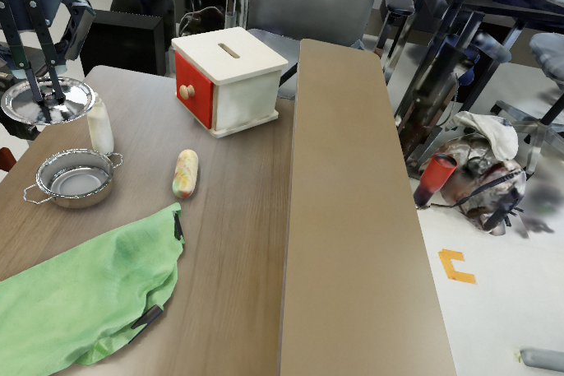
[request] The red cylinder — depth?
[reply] 1.565 m
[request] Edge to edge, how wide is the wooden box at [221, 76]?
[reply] 0.186 m
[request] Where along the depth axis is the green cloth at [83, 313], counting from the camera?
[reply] 0.405 m
